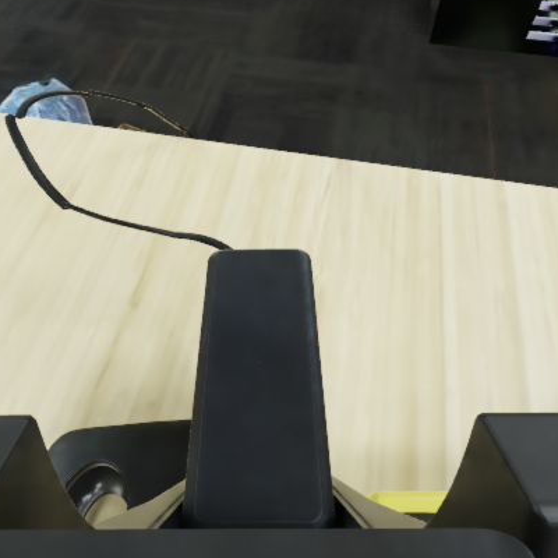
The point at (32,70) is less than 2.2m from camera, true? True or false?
true
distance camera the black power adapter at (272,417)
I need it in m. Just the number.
0.13
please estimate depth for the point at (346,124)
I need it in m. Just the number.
1.53
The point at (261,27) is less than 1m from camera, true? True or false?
false
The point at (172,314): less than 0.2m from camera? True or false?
false
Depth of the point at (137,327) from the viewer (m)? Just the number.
0.27
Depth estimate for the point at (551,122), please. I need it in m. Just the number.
1.54
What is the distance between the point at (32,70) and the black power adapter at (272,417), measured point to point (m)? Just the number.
1.89
